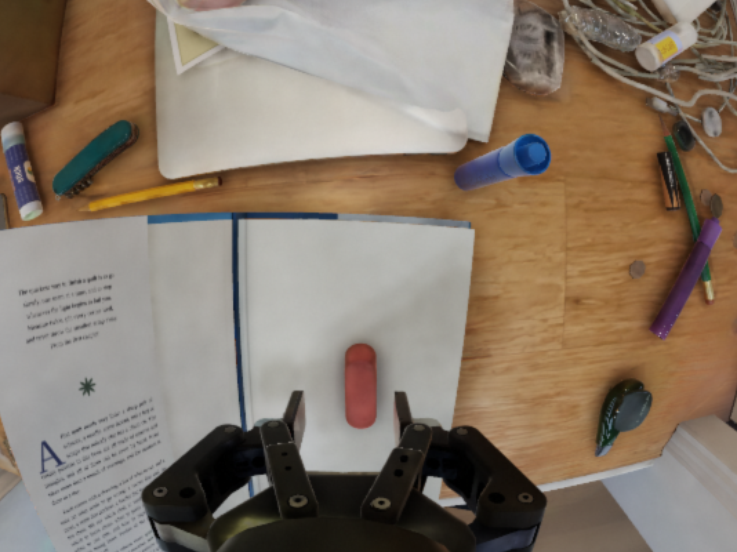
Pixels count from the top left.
Q: Moving forward 0.07m along where it's aimed, does the hand stay short of the white bag @ (358, 20)?
A: No.
Q: How far does the camera sit from the yellow pencil @ (210, 182)?
A: 0.256m.
Q: Is the gap between the fingertips and the silver laptop @ (291, 112) smaller than 0.46m?
A: Yes.
Q: gap between jaw tips and the point at (76, 11)?
A: 0.409m.
Q: In which direction and by how much should the end effector translate sideways to align with the yellow pencil @ (210, 182)?
A: Left: 0.100m.
